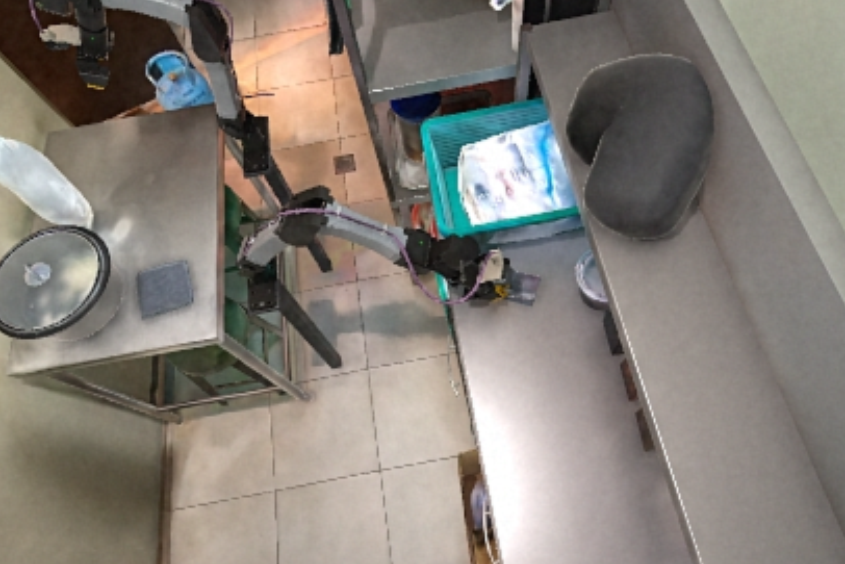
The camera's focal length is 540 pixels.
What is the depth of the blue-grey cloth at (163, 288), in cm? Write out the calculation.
Actual size ≈ 14.6 cm
Opposite edges: (137, 295), (191, 282)
Apparent size = sqrt((191 - 137)^2 + (295 - 282)^2) = 56 px
Distance from the camera = focal length * actual size / apparent size = 540 * 14.6 / 56 = 140.8 cm
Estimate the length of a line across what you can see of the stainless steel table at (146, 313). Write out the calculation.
Actual size ≈ 101.7 cm
Opposite edges: (112, 120), (165, 420)
Apparent size = sqrt((165 - 112)^2 + (420 - 120)^2) = 305 px
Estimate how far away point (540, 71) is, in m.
1.118
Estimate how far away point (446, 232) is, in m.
1.203
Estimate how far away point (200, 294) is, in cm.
142.3
